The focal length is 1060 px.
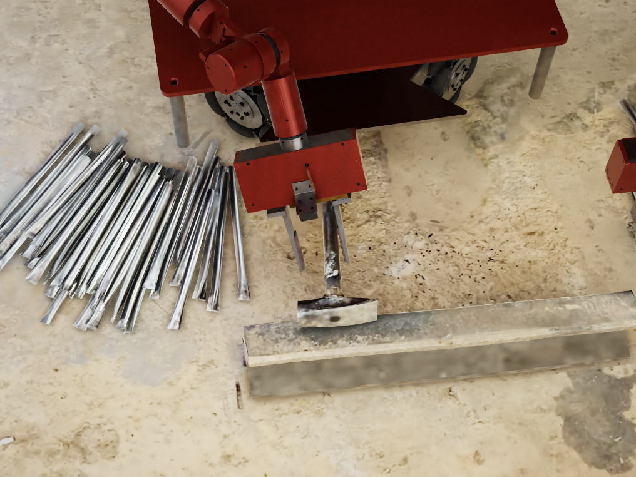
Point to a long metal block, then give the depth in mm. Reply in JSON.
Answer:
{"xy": [399, 352], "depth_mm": 1406}

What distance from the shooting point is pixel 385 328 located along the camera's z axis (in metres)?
1.395

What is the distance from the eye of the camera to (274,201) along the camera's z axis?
4.565 ft

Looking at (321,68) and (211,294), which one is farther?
(211,294)

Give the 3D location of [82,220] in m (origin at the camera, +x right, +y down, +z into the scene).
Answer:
(-0.347, -0.026, 1.557)

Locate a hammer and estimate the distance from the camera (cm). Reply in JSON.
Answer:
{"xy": [335, 315], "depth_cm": 137.2}

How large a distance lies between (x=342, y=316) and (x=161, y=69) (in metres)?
0.408

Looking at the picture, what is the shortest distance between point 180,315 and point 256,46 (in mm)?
426

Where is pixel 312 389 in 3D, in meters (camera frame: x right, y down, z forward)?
(-0.008, 0.206, 1.444)

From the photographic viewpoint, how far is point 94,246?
5.046 ft

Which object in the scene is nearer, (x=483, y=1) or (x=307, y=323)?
(x=307, y=323)

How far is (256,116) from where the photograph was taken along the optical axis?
160.2 cm

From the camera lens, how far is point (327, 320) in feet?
4.514

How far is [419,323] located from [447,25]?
0.413 metres

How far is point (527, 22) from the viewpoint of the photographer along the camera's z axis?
4.808 feet

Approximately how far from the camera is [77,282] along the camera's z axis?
59.47 inches

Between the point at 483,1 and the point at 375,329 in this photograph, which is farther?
the point at 483,1

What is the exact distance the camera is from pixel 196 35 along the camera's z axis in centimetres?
144.4

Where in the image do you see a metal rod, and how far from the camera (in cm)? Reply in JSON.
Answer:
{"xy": [208, 181], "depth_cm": 161.2}

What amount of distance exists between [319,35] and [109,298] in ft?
1.548
